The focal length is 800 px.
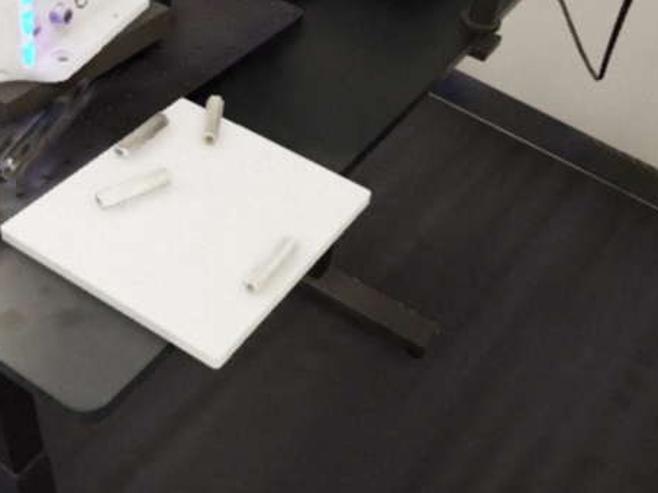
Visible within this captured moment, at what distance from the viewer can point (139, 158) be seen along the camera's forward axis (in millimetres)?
647

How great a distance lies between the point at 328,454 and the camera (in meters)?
1.510

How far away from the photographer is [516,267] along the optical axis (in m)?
1.941

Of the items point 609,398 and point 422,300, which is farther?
point 422,300

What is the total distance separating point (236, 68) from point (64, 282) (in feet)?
1.003

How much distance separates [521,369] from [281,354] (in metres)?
0.517

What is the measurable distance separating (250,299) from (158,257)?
75 millimetres

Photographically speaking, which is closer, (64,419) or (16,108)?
(16,108)

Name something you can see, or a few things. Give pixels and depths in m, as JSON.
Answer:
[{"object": "white slab", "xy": [158, 270], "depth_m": 0.567}, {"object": "small off-white tube", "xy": [260, 274], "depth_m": 0.561}]

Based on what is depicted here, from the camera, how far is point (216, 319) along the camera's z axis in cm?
54.4

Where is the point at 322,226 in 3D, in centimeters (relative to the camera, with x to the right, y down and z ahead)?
(-0.5, -1.5, 62.2)

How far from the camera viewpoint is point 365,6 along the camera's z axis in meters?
0.902

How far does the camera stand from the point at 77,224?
58.7 cm

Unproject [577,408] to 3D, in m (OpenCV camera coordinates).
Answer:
(0.518, 0.337, 1.670)

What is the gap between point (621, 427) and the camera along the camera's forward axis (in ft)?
5.419

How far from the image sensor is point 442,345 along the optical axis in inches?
68.35

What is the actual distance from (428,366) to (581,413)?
32.9 cm

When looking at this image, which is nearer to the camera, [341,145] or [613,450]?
[341,145]
